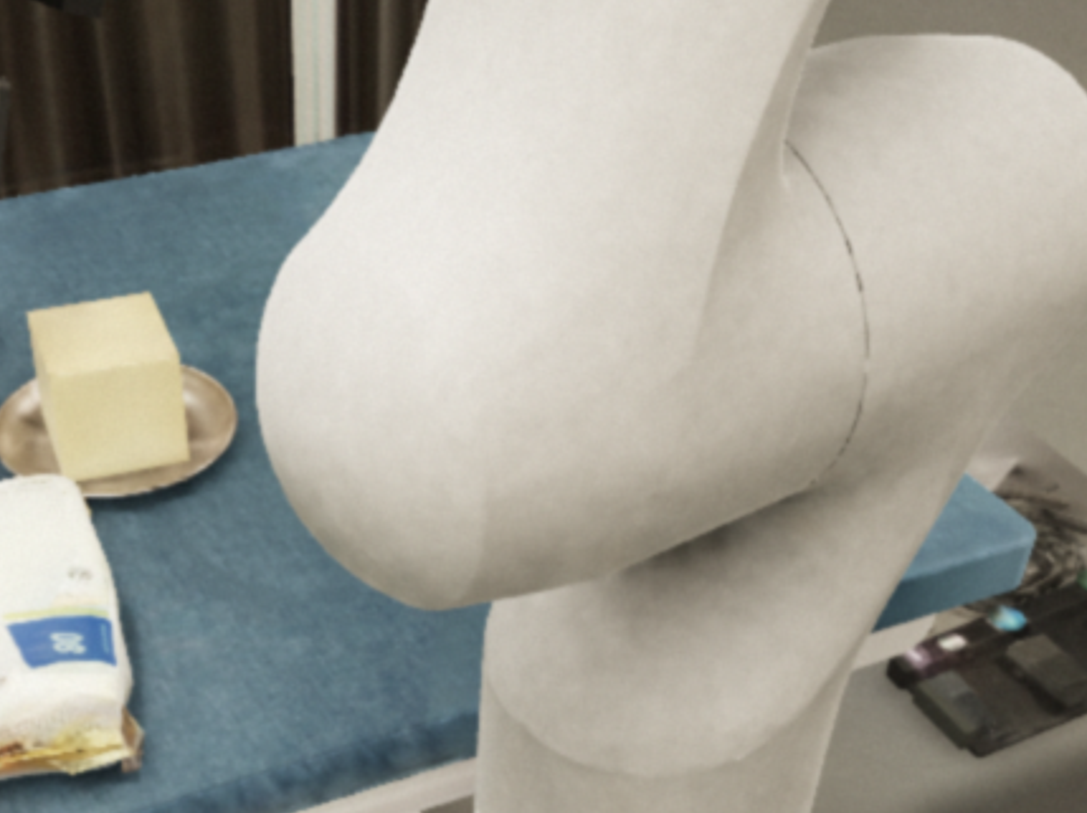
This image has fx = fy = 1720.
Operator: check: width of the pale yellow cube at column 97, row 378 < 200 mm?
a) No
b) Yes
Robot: b
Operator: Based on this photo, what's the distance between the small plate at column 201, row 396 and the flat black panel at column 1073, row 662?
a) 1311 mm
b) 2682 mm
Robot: a
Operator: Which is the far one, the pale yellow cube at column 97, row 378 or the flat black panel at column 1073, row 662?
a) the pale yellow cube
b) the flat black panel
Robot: b
